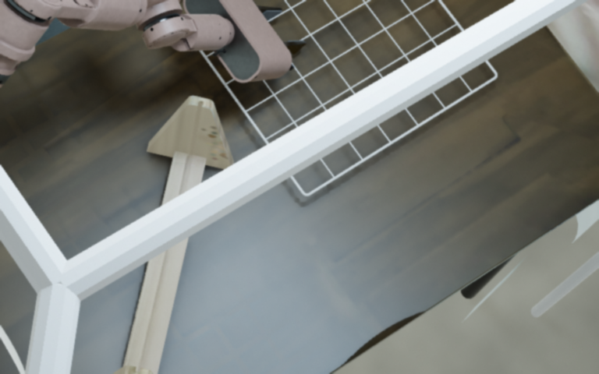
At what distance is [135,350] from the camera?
1768 millimetres

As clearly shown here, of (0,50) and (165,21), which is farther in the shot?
(165,21)

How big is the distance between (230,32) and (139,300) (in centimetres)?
37.5

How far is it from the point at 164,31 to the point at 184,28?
2.6 centimetres

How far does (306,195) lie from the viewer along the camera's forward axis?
186.9 centimetres

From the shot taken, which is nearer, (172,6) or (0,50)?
(0,50)

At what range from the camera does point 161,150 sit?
188.1 cm

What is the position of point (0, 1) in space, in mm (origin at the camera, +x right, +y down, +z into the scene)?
(-308, -191, 1389)

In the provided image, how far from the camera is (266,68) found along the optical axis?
1786 mm

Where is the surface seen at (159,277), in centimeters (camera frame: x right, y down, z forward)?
(-18.7, 12.2, 180.7)

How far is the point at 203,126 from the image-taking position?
177.5cm

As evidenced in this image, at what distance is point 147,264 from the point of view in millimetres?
1810

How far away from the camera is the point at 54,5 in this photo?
4.589ft

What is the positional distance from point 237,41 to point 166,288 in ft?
1.12

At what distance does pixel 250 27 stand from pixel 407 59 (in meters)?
0.28

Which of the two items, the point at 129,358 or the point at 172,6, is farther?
the point at 129,358

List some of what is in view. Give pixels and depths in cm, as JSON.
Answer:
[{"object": "light wooden stand", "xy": [201, 141], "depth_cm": 182.3}]

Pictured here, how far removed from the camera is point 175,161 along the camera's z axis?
1867 millimetres
